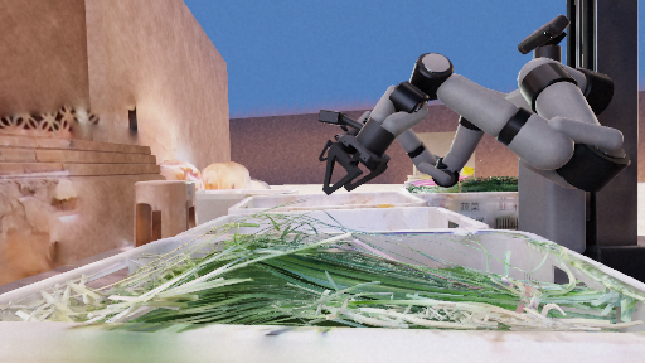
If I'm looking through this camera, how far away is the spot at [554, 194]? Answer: 914 mm.
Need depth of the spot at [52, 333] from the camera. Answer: 332 mm.
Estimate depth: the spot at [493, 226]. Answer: 1649 mm.
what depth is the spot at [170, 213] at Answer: 1634 mm.
